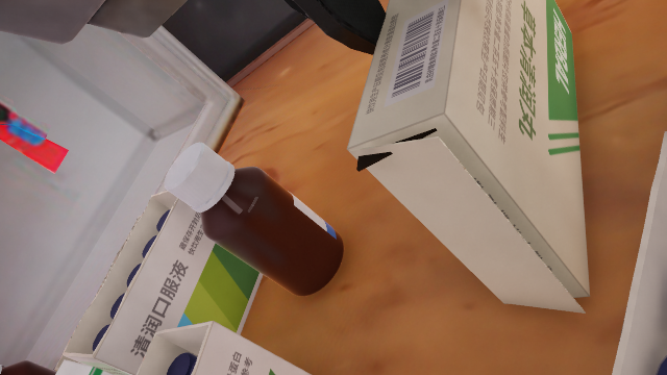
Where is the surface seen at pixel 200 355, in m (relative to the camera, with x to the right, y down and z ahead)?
(-0.047, 0.060, 0.176)

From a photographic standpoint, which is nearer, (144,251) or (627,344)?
(627,344)

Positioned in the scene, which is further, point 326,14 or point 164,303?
point 164,303

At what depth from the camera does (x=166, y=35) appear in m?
0.461

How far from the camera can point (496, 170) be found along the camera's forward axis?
0.446 ft

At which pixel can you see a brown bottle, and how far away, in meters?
[313, 252], 0.254 meters

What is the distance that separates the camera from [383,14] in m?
0.173

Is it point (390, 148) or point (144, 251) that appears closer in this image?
point (390, 148)

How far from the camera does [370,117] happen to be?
14.1 centimetres

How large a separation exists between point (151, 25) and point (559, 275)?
0.146 metres

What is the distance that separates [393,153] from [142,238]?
0.215 m

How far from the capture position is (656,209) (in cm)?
10.1

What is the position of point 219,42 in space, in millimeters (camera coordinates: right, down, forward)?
(-126, -160, 548)

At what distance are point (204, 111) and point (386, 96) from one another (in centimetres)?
37.0

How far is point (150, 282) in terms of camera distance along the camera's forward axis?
25.7cm

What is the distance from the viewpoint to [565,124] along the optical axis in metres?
0.203

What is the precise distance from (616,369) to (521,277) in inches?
3.07

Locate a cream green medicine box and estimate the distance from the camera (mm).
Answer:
(430, 101), 126 mm

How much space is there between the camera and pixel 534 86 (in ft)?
0.597
